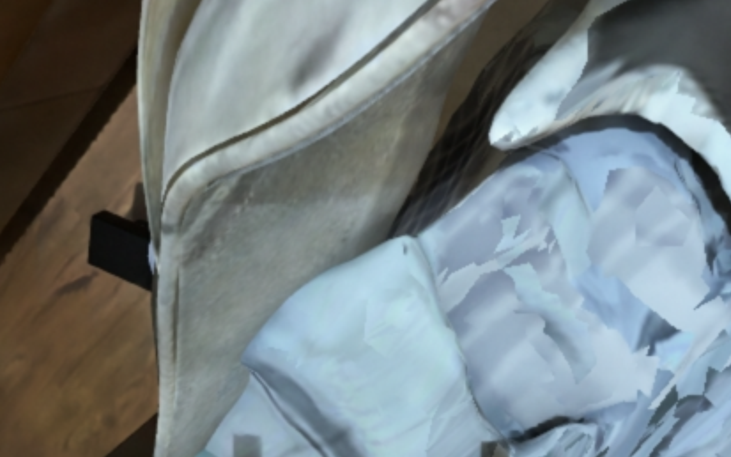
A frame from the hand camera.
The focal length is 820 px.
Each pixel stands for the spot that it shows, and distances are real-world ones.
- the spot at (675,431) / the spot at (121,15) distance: 839 mm
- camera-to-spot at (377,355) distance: 173 mm
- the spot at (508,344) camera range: 202 mm
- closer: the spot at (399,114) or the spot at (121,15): The spot at (399,114)
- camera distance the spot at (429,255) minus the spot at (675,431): -31 mm
